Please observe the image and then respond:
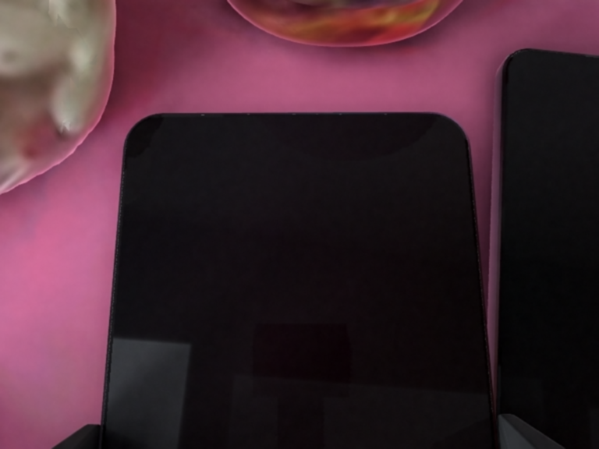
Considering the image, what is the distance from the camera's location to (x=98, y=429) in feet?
0.338

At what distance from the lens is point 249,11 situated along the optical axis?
0.145 meters

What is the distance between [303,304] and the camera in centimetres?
10.8

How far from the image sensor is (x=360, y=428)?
0.337 feet

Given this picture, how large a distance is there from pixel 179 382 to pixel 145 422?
0.033 ft

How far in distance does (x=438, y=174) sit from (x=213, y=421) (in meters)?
0.072

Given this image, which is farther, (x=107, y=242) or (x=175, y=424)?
(x=107, y=242)

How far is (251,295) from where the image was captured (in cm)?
10.9

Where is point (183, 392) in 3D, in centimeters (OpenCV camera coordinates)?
(-2.4, 3.4, 10.4)

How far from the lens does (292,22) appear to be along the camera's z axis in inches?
5.53

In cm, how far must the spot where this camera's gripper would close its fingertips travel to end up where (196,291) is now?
3.8

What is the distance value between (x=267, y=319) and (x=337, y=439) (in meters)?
0.028

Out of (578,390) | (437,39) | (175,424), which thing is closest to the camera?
(175,424)

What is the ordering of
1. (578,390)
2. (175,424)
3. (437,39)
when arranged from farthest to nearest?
(437,39), (578,390), (175,424)

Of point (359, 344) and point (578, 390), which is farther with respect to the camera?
point (578, 390)

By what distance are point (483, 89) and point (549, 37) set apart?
0.029m

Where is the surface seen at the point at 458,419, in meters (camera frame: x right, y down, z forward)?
(0.032, 0.039, 0.103)

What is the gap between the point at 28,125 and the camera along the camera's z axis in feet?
0.366

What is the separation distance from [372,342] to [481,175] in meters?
0.072

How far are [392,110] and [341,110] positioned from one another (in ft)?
0.052

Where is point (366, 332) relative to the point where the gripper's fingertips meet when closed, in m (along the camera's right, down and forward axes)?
(0.014, -0.023, 0.000)

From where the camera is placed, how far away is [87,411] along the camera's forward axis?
0.450 feet

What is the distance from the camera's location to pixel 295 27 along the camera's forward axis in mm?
142

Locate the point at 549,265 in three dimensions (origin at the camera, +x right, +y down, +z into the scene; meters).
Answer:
(0.067, 0.011, 0.137)

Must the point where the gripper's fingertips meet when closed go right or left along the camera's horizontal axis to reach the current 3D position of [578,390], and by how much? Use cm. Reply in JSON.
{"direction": "right", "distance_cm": 7.1}
